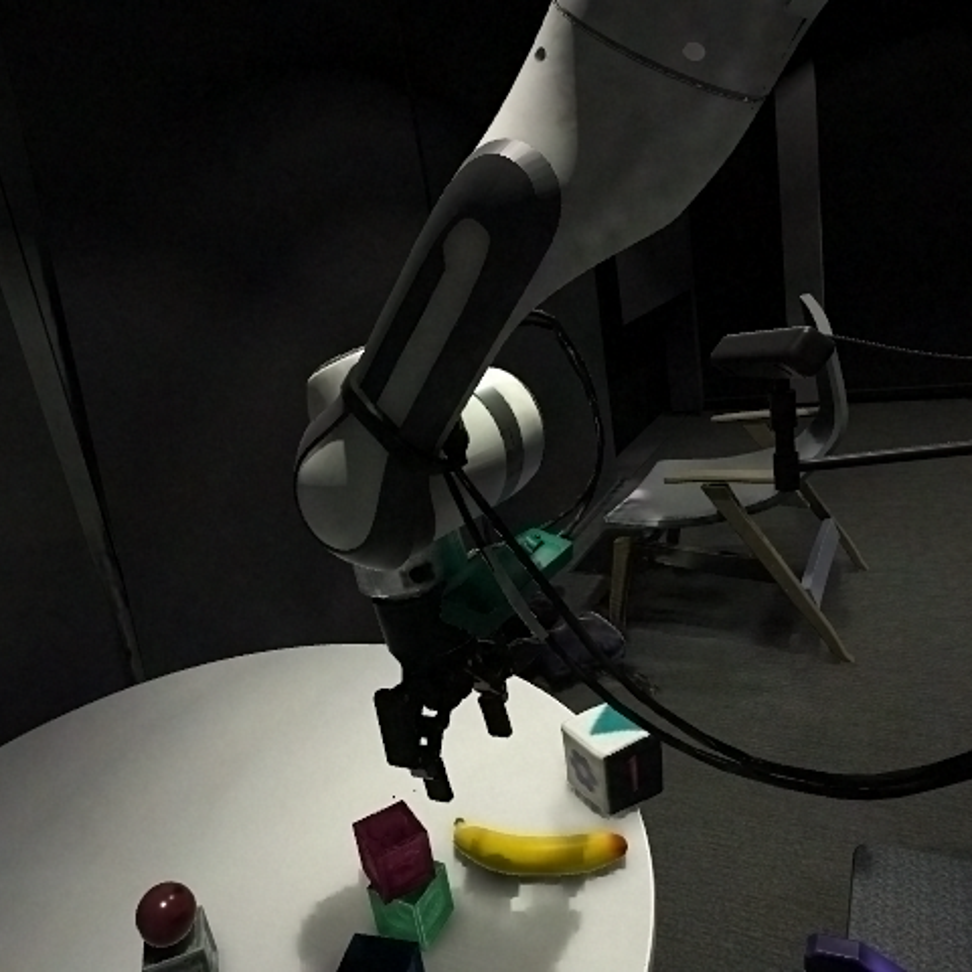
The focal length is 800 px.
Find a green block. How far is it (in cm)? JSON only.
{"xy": [428, 914], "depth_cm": 72.8}
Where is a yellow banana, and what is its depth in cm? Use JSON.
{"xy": [561, 855], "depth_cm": 76.5}
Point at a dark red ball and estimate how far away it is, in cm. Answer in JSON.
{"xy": [169, 906], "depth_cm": 69.7}
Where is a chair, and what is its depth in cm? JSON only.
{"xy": [679, 478], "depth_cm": 241.6}
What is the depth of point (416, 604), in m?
0.595
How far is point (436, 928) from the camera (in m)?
0.738
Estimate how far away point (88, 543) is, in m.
1.533
